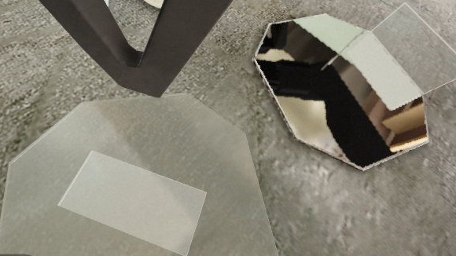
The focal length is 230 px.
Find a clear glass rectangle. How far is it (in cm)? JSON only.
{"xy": [171, 206], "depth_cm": 12.7}
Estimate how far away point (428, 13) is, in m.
0.266
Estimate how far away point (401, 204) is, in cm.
15.4
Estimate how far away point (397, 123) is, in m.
0.180
